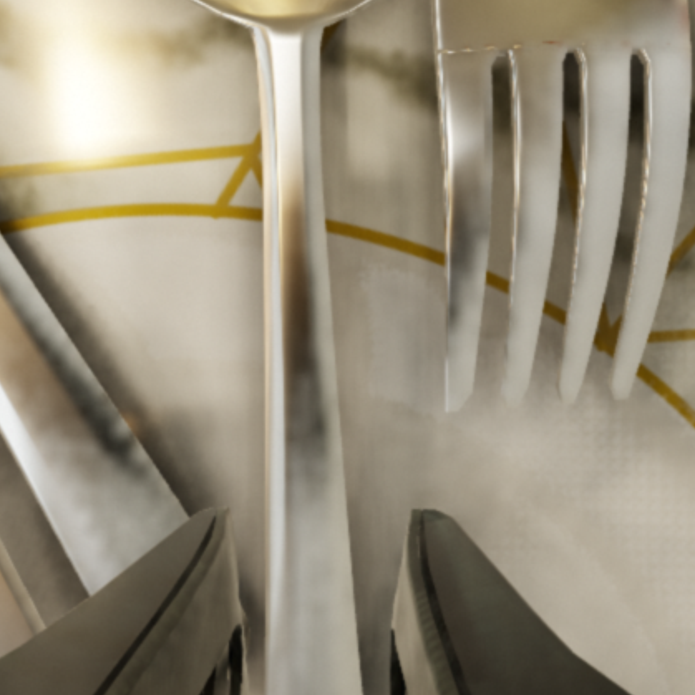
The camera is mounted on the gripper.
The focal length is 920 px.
the surface at (680, 652) distance from the surface at (189, 639): 8.1 cm
3D dist the surface at (410, 297) to the surface at (72, 382): 4.0 cm
distance the surface at (191, 616) to the surface at (140, 53): 6.0 cm
depth order the surface at (72, 382) vs the surface at (189, 639) - farther: The surface at (72, 382)
